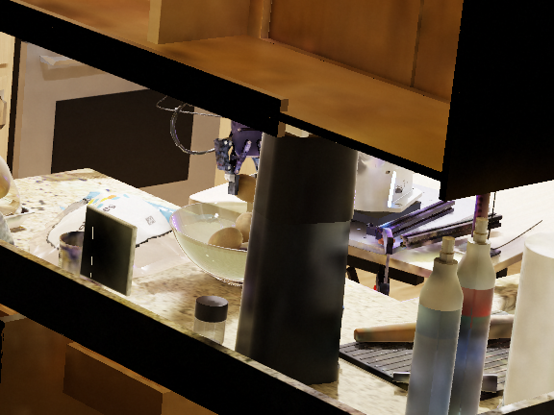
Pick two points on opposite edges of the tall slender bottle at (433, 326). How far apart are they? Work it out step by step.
Real size ≈ 6.2 cm
Edges: (416, 324), (458, 329)
Size in pixels = √((458 − 416)² + (329 − 324)²) = 42 px
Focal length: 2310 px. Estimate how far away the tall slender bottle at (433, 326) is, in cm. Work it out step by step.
Distance = focal length × real size / size in pixels = 2310 × 6.2 / 42 = 341.0 cm
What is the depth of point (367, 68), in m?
3.729
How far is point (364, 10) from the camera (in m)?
3.717
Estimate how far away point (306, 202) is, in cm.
367.2
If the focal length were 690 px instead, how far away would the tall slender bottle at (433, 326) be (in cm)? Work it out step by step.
Distance = focal length × real size / size in pixels = 690 × 6.2 / 42 = 101.9 cm
